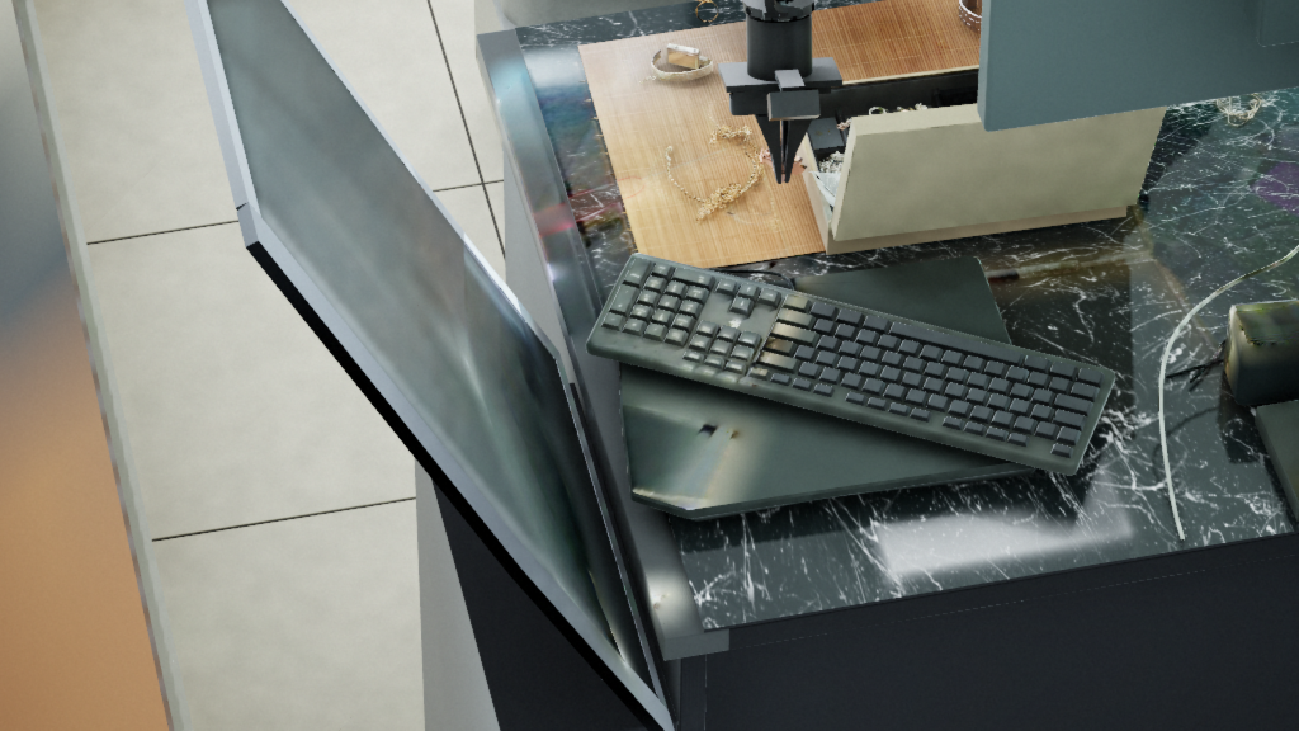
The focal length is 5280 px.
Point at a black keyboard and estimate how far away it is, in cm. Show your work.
Position in the image: (741, 353)
Edges: (606, 301), (1097, 424)
Apparent size = √((1097 - 606)² + (424 - 301)²) = 506 px
Physical size ≈ 43.7 cm
Depth = focal length · physical size / apparent size = 5280 · 43.7 / 506 = 456.0 cm
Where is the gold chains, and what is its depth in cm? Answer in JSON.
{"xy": [736, 194], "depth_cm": 468.7}
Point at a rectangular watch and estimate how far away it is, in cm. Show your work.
Position in the image: (676, 55)
Edges: (651, 62), (712, 62)
Apparent size = 712 - 651 = 61 px
Physical size ≈ 5.6 cm
Depth = focal length · physical size / apparent size = 5280 · 5.6 / 61 = 484.7 cm
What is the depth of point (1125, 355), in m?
4.559
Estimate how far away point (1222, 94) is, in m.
4.108
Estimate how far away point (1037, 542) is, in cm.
440.4
